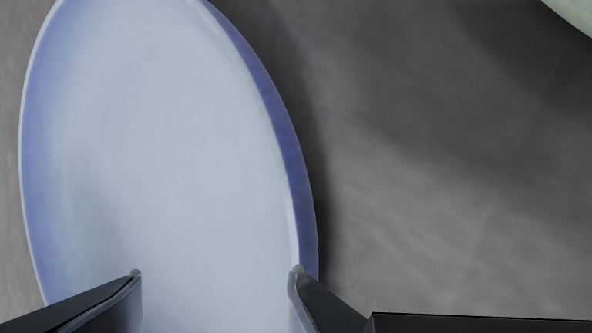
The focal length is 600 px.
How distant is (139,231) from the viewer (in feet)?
0.904

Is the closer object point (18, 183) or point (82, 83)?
point (82, 83)

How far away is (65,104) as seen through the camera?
29.4 cm

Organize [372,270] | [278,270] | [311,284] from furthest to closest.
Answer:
1. [278,270]
2. [372,270]
3. [311,284]

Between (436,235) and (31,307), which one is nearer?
(436,235)

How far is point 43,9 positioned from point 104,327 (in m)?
0.268

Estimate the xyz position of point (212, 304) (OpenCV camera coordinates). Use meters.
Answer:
(-0.034, 0.056, 0.243)

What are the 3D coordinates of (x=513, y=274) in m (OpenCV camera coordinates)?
(0.056, 0.027, 0.153)

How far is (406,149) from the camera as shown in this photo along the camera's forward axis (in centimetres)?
17.1

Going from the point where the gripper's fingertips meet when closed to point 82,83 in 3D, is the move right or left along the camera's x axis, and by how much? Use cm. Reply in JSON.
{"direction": "left", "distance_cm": 8.5}

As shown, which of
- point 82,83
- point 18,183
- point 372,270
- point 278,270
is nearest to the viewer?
point 372,270

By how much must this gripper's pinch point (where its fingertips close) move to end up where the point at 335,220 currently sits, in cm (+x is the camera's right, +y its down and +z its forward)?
(2.9, -1.0, 7.0)

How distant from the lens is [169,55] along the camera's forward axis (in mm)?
241

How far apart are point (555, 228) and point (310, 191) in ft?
0.226

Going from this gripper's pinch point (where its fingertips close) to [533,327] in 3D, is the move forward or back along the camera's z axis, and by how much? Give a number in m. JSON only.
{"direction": "back", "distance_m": 0.079}

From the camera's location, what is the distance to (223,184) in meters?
0.227

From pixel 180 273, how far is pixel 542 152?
163 mm

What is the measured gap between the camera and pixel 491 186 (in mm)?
154

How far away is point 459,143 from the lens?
159mm

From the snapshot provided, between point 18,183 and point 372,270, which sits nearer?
point 372,270

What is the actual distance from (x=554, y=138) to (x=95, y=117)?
0.217 m

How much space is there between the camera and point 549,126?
142 mm

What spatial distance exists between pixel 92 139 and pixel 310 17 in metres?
0.151

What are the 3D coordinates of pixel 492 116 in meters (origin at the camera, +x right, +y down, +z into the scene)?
(0.050, -0.013, 0.151)

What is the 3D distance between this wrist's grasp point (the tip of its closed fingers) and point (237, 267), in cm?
10.6

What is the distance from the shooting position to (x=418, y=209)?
6.72 inches

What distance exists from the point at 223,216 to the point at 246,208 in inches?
0.56
